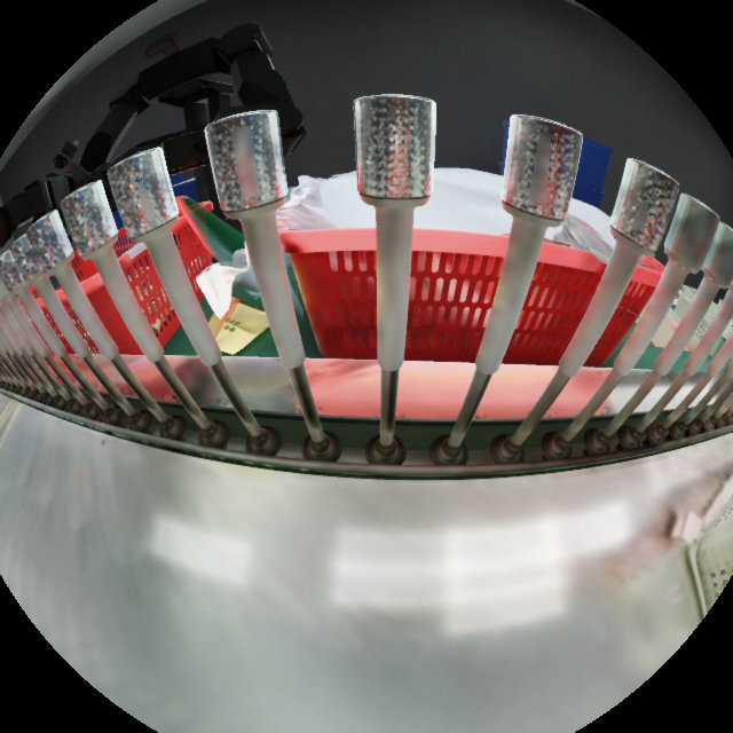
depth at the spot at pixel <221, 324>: 43 centimeters
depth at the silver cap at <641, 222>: 7 centimeters
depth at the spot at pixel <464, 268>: 26 centimeters
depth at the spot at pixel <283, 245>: 23 centimeters
